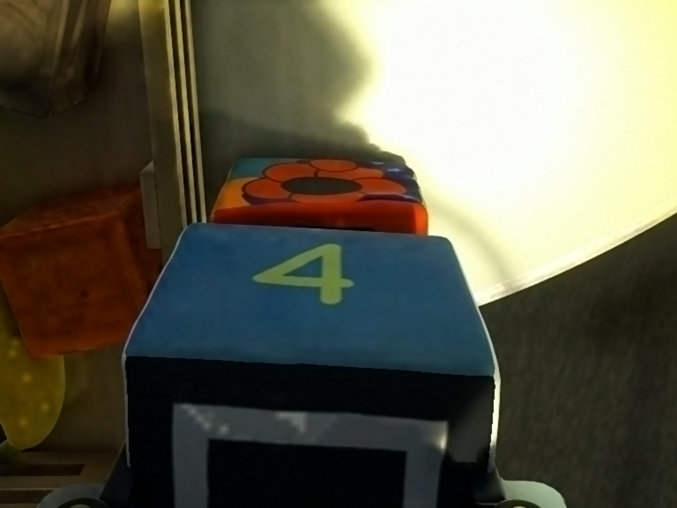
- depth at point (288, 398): 0.15 m
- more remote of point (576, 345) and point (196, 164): Point (576, 345)
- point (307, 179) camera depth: 0.29 m
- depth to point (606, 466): 1.63 m
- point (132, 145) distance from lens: 0.33 m
